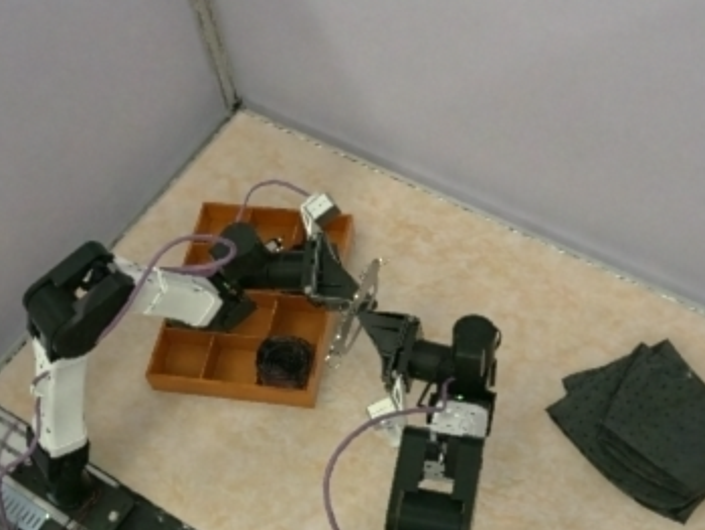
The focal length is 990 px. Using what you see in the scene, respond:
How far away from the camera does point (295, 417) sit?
1547mm

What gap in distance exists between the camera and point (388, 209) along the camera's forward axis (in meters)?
1.759

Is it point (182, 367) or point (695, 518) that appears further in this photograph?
point (182, 367)

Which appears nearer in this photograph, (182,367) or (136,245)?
(182,367)

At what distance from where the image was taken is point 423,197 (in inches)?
69.52

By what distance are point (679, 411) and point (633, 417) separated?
67mm

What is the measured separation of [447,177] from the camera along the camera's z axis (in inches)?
70.14

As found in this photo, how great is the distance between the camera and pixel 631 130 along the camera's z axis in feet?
4.664

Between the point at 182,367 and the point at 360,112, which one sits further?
the point at 360,112

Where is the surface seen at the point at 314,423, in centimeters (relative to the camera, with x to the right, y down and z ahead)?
(-5.9, 24.5, 153.8)

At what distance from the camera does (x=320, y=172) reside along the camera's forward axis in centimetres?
182.4

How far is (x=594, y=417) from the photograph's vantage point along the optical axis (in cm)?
146.8

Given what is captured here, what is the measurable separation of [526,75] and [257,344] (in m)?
0.592

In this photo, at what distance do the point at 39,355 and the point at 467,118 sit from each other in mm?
763

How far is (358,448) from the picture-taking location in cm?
150.6

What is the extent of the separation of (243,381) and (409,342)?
369 mm

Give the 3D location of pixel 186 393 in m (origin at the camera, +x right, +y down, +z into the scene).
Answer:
(-0.262, 0.204, 1.590)
